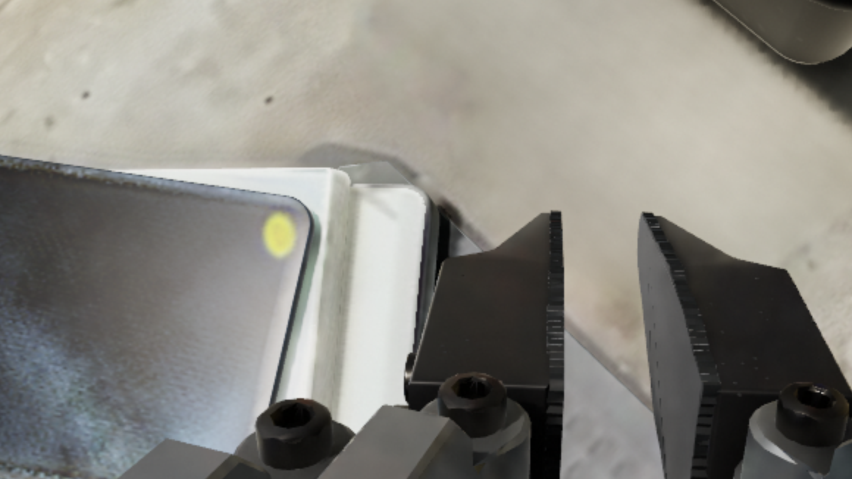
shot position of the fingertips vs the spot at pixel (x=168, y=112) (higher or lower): lower
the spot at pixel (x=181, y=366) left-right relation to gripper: left
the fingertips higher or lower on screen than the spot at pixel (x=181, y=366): higher
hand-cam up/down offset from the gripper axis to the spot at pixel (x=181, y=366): down by 5 centimetres
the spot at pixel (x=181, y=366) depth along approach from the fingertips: 4 centimetres
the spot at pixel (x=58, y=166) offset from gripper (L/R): left by 13 centimetres
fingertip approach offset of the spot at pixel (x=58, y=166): 8 centimetres
